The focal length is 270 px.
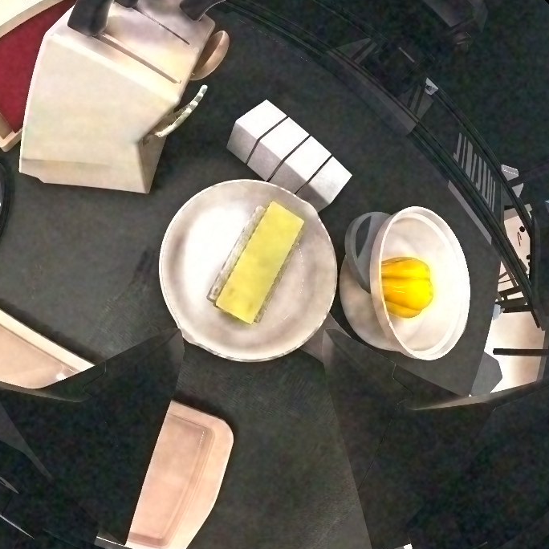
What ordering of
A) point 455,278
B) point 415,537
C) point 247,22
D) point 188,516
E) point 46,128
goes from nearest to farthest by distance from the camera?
point 415,537, point 46,128, point 188,516, point 455,278, point 247,22

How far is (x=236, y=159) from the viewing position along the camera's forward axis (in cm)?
20.6

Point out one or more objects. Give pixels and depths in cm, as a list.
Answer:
- white block (300, 164): 18.1 cm
- cream knife block (68, 98): 7.6 cm
- light grey-beige pot (428, 332): 21.3 cm

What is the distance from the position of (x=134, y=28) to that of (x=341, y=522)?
39.2 cm

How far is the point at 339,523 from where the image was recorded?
0.623 ft

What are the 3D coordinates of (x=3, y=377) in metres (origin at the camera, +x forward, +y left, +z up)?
(0.117, 0.196, -0.073)

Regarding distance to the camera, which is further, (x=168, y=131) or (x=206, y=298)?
(x=206, y=298)

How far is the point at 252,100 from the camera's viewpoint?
220 millimetres

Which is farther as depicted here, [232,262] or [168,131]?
[232,262]

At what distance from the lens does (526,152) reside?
33.5 centimetres

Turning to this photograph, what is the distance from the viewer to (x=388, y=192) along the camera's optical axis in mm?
259

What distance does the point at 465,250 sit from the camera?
0.300 metres

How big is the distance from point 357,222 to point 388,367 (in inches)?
5.01

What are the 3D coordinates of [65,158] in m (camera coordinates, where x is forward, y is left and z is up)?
(0.120, 0.124, 0.071)

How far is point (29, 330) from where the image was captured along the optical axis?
0.125m

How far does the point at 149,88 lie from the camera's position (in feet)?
0.263

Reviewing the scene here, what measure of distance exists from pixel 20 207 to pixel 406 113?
1.348 ft

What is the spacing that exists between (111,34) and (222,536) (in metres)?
0.328
